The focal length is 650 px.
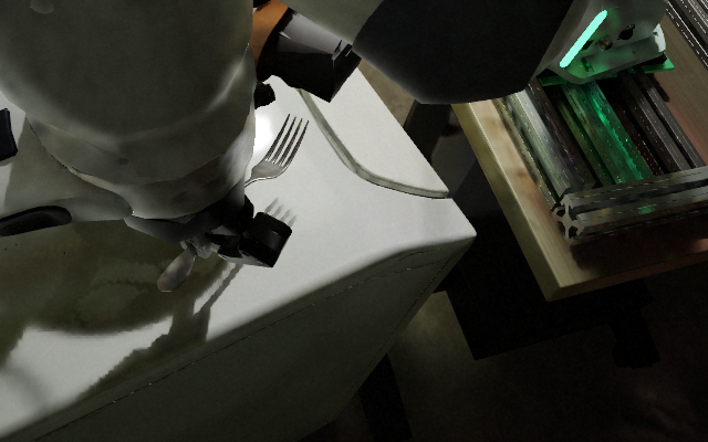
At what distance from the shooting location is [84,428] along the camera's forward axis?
484 millimetres

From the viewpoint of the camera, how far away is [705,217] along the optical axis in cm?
70.4

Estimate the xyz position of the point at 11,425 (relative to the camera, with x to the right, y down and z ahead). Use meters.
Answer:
(-0.222, 0.133, 0.419)

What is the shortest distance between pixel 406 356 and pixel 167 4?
1387 millimetres

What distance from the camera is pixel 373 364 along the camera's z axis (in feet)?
3.317

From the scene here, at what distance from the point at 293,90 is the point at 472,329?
0.813m

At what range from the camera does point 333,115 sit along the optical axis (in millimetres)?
637

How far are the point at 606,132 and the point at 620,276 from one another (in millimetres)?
156

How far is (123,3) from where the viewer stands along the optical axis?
0.494 ft

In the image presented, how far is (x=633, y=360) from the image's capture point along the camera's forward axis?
4.877ft

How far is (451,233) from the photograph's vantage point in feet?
2.079

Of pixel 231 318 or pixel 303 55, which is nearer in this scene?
pixel 303 55

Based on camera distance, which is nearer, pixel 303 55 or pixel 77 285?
pixel 303 55

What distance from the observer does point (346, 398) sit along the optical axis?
118.0 centimetres

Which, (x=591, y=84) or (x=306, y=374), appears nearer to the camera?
(x=591, y=84)

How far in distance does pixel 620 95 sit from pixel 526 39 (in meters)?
0.628

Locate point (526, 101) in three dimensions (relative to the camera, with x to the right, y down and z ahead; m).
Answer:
(0.181, -0.126, 0.681)
